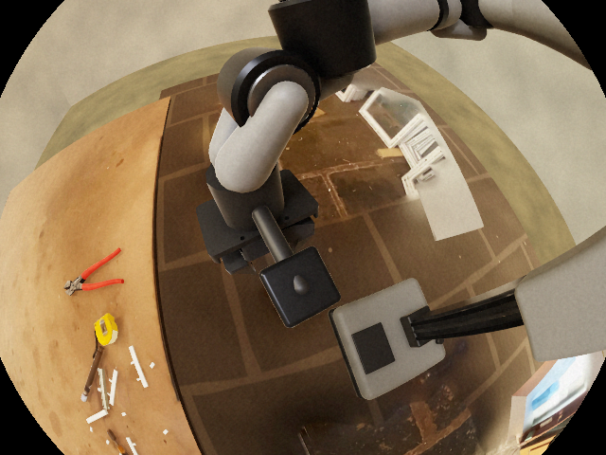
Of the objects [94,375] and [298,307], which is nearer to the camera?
[298,307]

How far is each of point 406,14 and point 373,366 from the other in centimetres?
106.6

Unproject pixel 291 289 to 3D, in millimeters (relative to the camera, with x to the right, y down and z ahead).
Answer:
(-7, 38, 137)

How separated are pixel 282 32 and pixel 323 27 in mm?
27

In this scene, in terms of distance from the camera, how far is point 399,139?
1.751 metres

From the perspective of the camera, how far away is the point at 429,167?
162.2 cm

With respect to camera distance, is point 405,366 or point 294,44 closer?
point 294,44

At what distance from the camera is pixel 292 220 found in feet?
0.612

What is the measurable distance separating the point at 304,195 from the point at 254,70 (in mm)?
122

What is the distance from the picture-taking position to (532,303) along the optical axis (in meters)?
0.221

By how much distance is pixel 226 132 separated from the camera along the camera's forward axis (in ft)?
0.468

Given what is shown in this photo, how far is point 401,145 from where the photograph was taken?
1.716 m

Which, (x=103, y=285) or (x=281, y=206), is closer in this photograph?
(x=281, y=206)

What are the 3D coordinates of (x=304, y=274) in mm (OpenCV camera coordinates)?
(1, 29, 141)

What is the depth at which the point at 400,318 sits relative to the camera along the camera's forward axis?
3.046 feet

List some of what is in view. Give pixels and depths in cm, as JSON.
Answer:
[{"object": "red handled cutting pliers", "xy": [70, 288], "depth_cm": 32.9}, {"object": "yellow tape measure", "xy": [101, 333], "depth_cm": 29.2}, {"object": "brown rod", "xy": [94, 369], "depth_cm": 26.1}]

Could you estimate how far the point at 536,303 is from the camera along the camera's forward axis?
0.213m

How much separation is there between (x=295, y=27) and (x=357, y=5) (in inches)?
1.50
